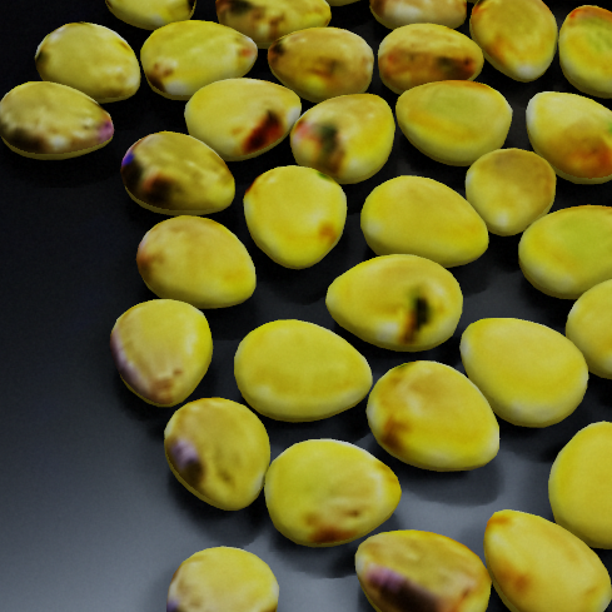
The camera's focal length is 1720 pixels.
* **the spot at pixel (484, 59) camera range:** 17.9 inches
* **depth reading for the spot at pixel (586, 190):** 16.7 inches
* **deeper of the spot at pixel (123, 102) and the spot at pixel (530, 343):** the spot at pixel (123, 102)
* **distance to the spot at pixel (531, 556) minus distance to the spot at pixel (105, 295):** -2.5 inches
